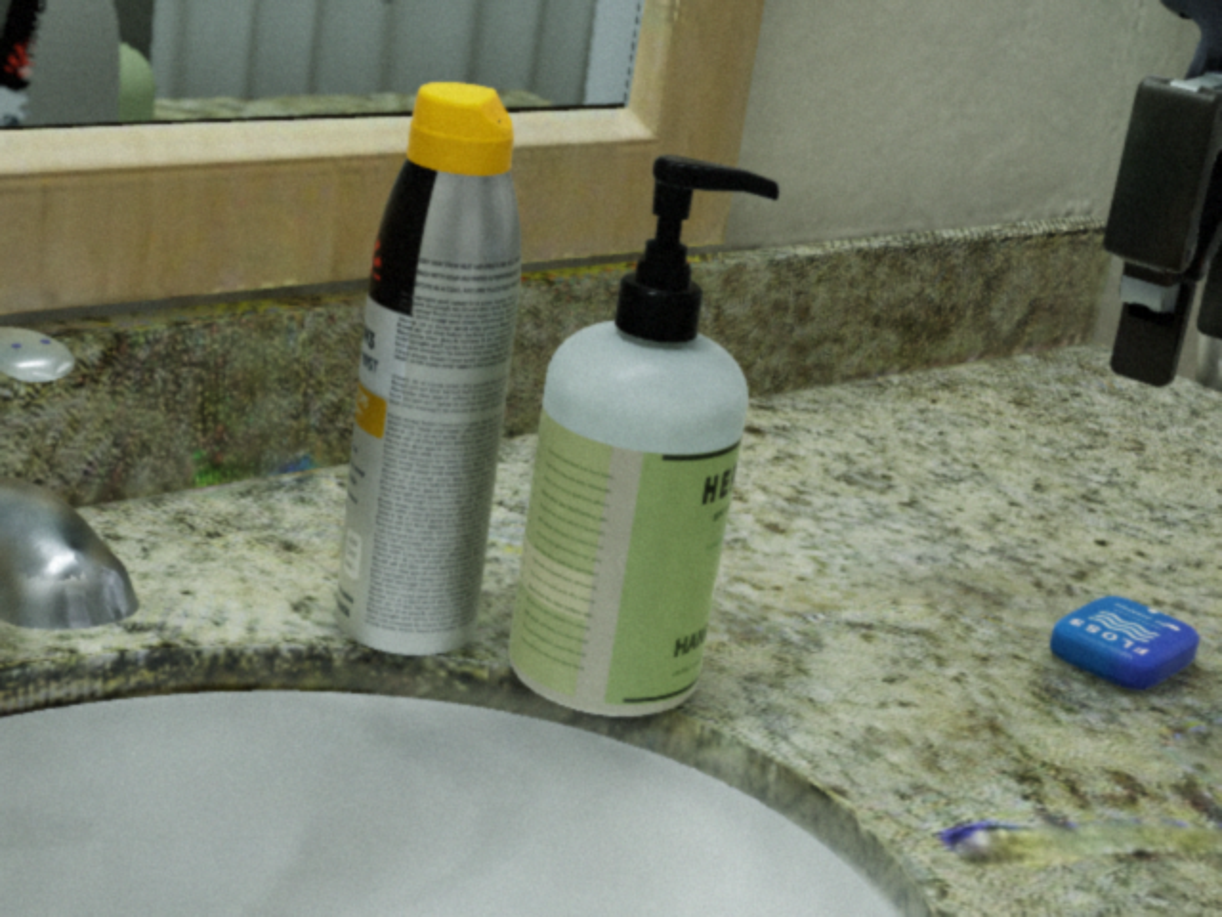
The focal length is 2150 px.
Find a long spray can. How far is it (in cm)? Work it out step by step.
Location: (405, 541)
Endpoints: (402, 653), (456, 173)
Apparent span = √((456 - 402)² + (653 - 173)²) = 483 px
Real span ≈ 16.9 cm
Distance from the camera = focal length · real span / apparent span = 2150 · 16.9 / 483 = 75.2 cm
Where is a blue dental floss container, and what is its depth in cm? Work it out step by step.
Location: (1138, 639)
Endpoints: (1065, 617), (1184, 668)
Apparent span = √((1184 - 1065)² + (668 - 617)²) = 129 px
Real span ≈ 4.9 cm
Distance from the camera = focal length · real span / apparent span = 2150 · 4.9 / 129 = 81.7 cm
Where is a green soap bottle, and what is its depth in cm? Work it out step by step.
Location: (613, 476)
Endpoints: (529, 506), (725, 536)
Apparent span = √((725 - 529)² + (536 - 506)²) = 198 px
Real span ≈ 6.7 cm
Distance from the camera = focal length · real span / apparent span = 2150 · 6.7 / 198 = 72.8 cm
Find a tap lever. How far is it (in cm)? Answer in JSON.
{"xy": [37, 360], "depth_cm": 62.4}
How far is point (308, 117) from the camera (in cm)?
83.9
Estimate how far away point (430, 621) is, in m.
0.75
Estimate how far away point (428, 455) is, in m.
0.72
